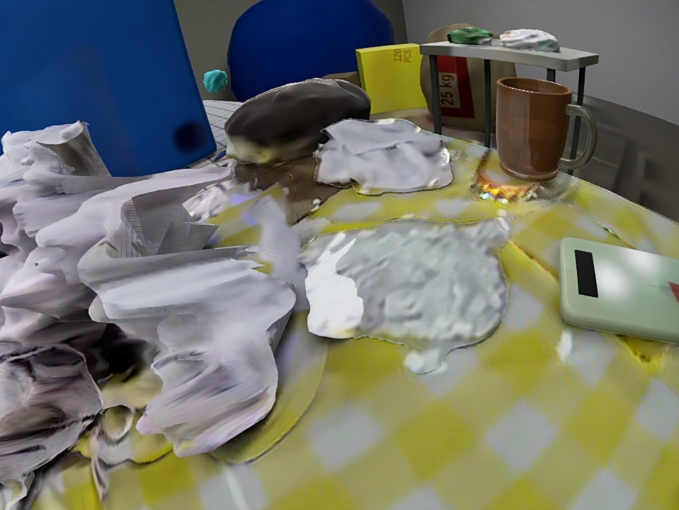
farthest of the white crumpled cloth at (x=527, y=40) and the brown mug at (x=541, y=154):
The white crumpled cloth.
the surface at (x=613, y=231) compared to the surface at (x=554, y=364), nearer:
The surface at (x=554, y=364).
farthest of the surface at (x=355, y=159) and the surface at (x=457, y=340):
The surface at (x=355, y=159).
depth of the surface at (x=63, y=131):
20 cm.
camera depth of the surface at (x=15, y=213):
14 cm.
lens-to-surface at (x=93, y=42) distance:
31 cm.
